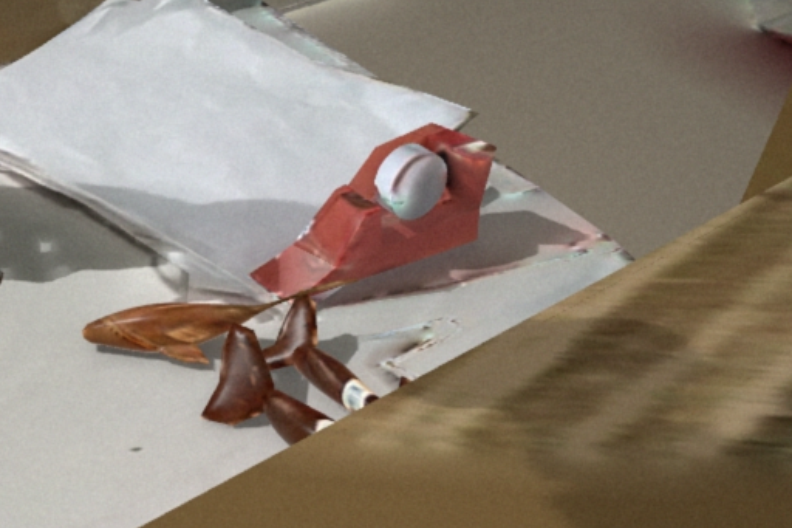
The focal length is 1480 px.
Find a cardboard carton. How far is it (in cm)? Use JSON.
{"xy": [385, 414], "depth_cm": 73.8}
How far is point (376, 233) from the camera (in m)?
1.264
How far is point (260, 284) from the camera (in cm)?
128.6
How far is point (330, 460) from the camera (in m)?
0.708
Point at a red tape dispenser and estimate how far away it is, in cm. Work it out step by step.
Position in the image: (402, 180)
Edges: (358, 172), (392, 269)
Apparent span = sqrt((392 - 358)^2 + (269 - 172)^2) = 103 px
Physical span ≈ 9.2 cm
Distance from the camera = focal length * physical span / apparent span = 1480 * 9.2 / 103 = 132.2 cm
